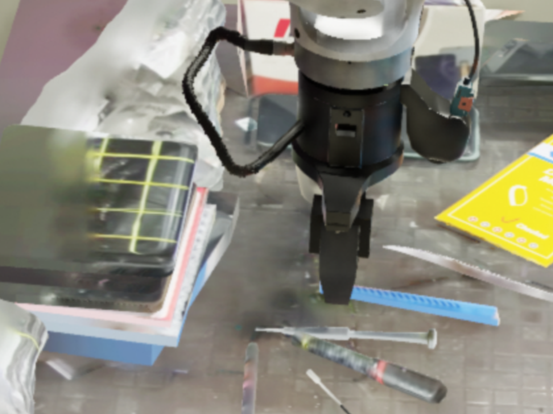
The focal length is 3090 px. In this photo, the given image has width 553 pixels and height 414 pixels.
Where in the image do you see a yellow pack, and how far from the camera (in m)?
[527, 205], 2.232 m

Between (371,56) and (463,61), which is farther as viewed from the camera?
(463,61)

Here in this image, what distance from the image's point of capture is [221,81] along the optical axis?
2358 millimetres

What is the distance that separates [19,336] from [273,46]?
10.06 inches

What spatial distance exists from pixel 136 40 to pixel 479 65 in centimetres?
26.6

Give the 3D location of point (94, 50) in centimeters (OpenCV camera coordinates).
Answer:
(-13.2, -11.4, 224.8)

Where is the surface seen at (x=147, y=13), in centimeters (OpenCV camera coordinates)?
(-9.5, -14.2, 227.0)

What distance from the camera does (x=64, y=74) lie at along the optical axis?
2236 millimetres

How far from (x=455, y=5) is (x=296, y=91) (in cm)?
14.3

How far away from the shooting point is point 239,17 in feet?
7.69

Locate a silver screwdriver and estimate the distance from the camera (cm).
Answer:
(432,338), 208.8 cm

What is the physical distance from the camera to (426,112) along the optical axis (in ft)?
6.51

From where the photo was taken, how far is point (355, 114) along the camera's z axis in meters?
1.96

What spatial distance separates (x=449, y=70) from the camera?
2.33 meters

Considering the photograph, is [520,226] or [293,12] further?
[520,226]

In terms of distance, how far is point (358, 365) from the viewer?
2.06 metres

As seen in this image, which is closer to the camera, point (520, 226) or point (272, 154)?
point (272, 154)

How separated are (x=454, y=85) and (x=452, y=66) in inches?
0.65

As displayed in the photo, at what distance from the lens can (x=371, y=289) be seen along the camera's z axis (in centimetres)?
214.0
